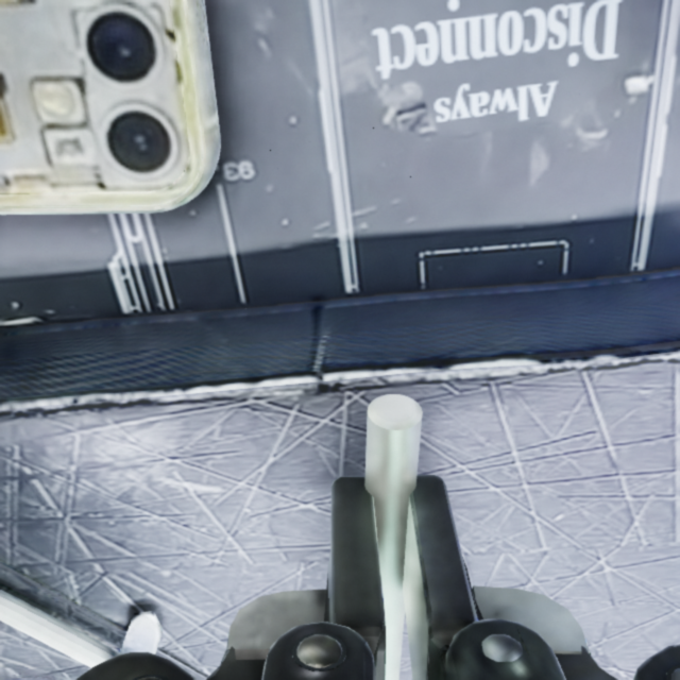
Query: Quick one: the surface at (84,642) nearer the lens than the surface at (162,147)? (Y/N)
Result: N
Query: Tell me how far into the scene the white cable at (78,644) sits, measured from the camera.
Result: 16.0 cm from the camera.
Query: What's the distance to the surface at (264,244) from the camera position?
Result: 14.5 cm from the camera.
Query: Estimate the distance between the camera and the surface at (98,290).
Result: Estimated at 15.2 cm.
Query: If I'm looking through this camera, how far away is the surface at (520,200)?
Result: Around 13.8 cm.
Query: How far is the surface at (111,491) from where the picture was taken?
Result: 14.5 cm or so.
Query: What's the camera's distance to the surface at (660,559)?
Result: Its depth is about 15.1 cm.
